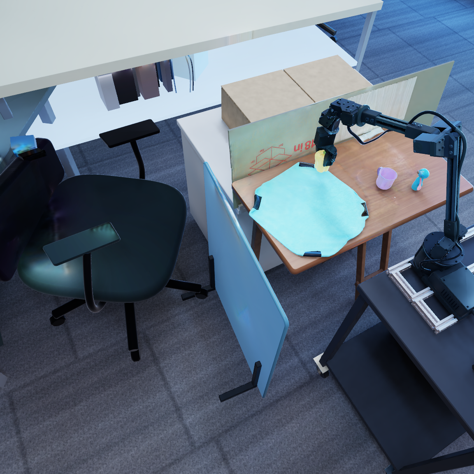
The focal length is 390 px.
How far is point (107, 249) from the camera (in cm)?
127.4
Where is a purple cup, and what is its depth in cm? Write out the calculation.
Position in the image: (385, 181)
Edge pixels: (385, 189), (387, 167)
Apparent size = sqrt((387 - 385)^2 + (189 - 167)^2) = 22 px
Physical size: about 6.5 cm
Depth = focal length * physical size / apparent size = 390 * 6.5 / 22 = 115.2 cm
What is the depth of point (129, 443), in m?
1.364
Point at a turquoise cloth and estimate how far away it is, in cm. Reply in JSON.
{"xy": [298, 194], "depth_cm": 112.9}
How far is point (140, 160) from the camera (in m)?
1.424
